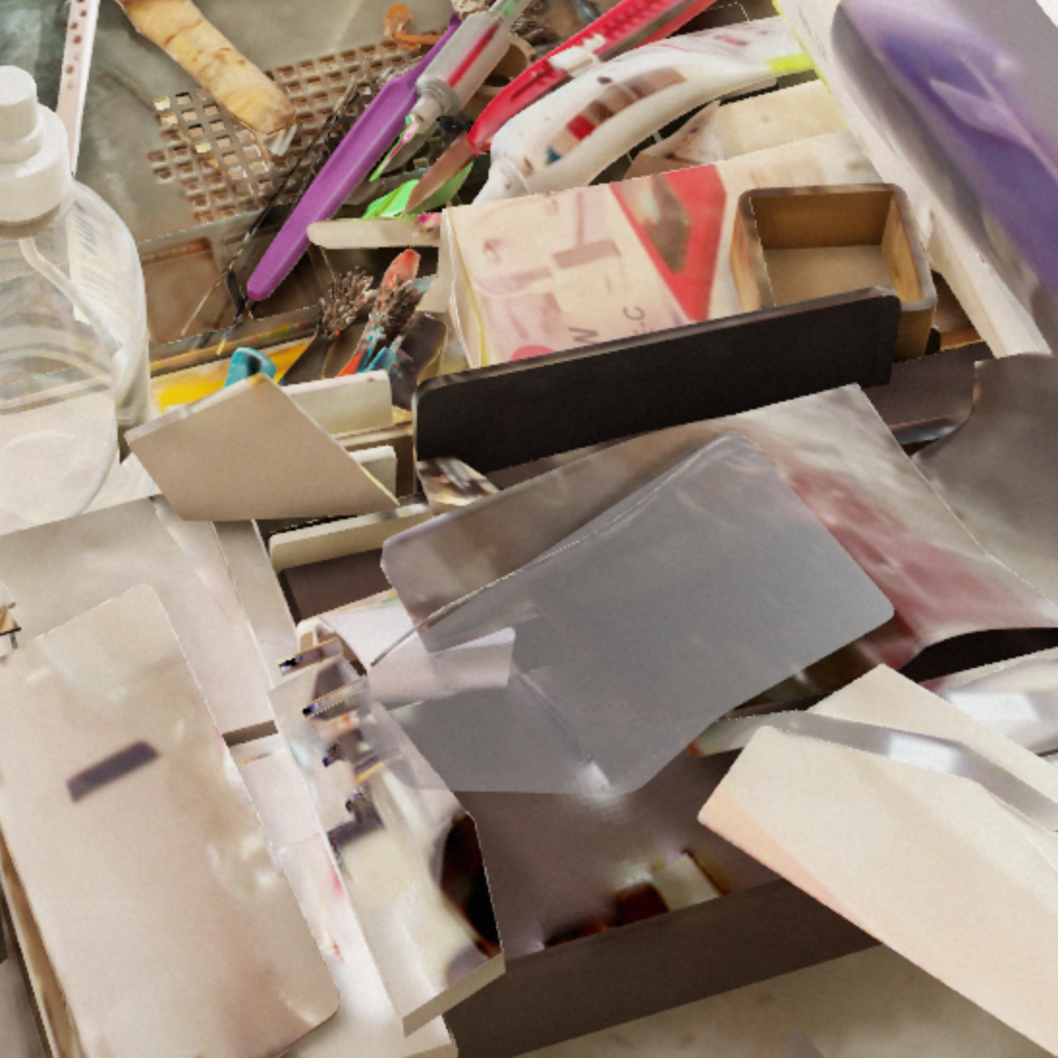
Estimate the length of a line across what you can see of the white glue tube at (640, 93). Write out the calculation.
Actual size ≈ 2.8 cm
Edges: (621, 56), (659, 129)
Size in the image = √((659 − 621)² + (129 − 56)²) = 82 px
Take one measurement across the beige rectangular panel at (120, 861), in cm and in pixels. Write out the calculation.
Actual size ≈ 6.7 cm
Edges: (29, 903), (252, 801)
Size in the image = √((252 − 29)² + (903 − 801)²) = 245 px
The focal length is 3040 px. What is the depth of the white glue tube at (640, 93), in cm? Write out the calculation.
Depth = focal length × actual size ÷ size in the image = 3040 × 2.8 ÷ 82 = 103.8 cm
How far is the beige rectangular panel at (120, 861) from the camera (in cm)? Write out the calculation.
Depth = focal length × actual size ÷ size in the image = 3040 × 6.7 ÷ 245 = 83.1 cm
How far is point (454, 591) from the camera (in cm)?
83.5
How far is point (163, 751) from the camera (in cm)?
83.7
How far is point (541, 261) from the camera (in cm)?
97.1
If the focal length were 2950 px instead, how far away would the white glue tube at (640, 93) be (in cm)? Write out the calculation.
Depth = focal length × actual size ÷ size in the image = 2950 × 2.8 ÷ 82 = 100.7 cm
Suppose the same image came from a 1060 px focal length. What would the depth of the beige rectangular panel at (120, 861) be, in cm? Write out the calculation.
Depth = focal length × actual size ÷ size in the image = 1060 × 6.7 ÷ 245 = 29.0 cm
